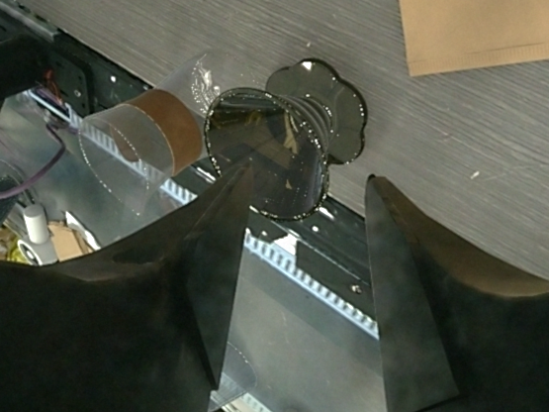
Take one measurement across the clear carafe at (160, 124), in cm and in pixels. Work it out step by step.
True span ≈ 15.1 cm
Endpoints: (99, 179), (237, 55)
Apparent span = √((237 - 99)² + (179 - 55)²) = 186 px
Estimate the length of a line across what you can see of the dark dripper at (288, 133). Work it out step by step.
True span ≈ 7.9 cm
Endpoints: (242, 87), (329, 174)
Apparent span = √((329 - 242)² + (174 - 87)²) = 123 px
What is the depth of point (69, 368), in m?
0.046
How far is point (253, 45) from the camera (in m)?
0.369
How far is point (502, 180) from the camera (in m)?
0.309
